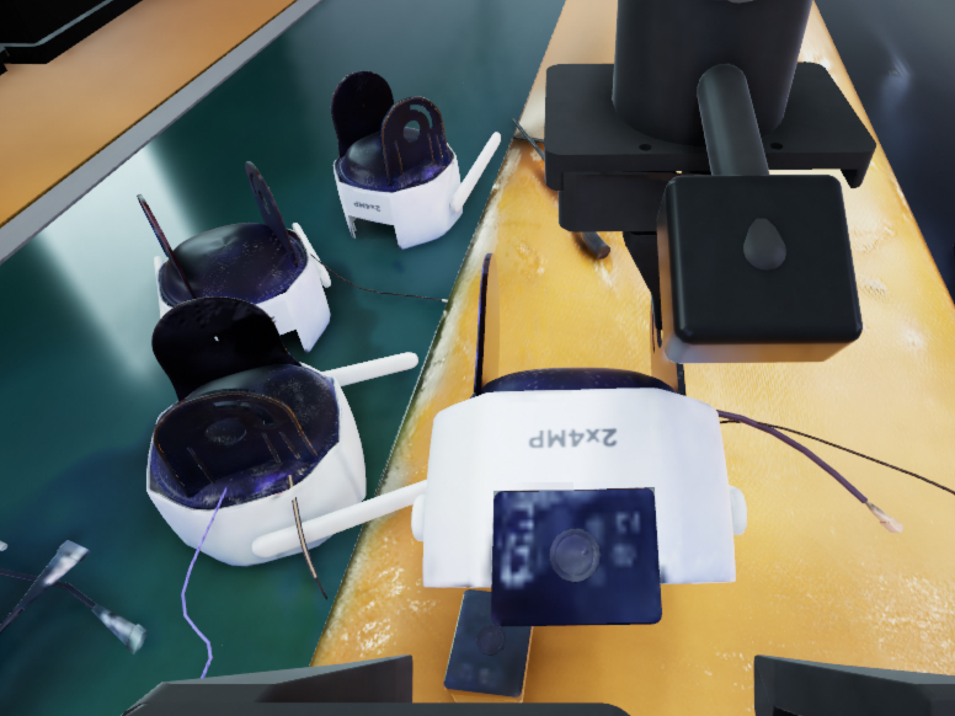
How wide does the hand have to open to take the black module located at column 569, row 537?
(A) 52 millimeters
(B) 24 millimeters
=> (A) 52 millimeters
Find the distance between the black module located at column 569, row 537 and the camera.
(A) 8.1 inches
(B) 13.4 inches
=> (A) 8.1 inches
